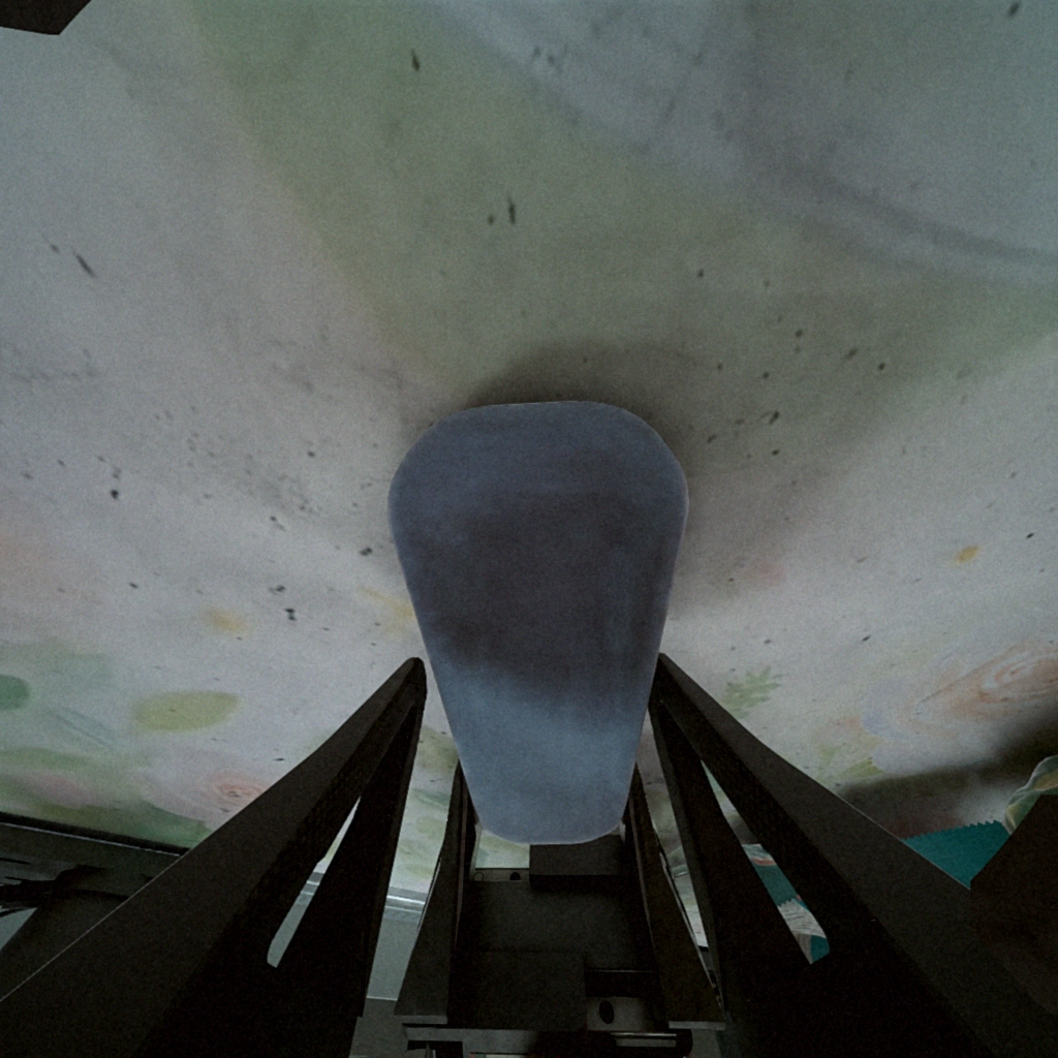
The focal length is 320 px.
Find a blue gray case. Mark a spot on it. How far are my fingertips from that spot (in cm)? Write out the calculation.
Where the fingertips would meet: pixel (536, 672), depth ~ 9.6 cm
Blue gray case: pixel (496, 539), depth ~ 5.3 cm
Forward = object depth - fingertip depth = 5.3 - 9.6 = -4.3 cm
Right of the fingertips ~ -0.8 cm
Down from the fingertips ~ -4.1 cm
Total distance = sqrt(forward**2 + right**2 + down**2) = sqrt((-4.3)**2 + (-0.8)**2 + (-4.1)**2) = 6.0 cm
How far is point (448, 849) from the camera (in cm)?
13.1
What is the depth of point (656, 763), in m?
0.158
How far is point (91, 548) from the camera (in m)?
0.096
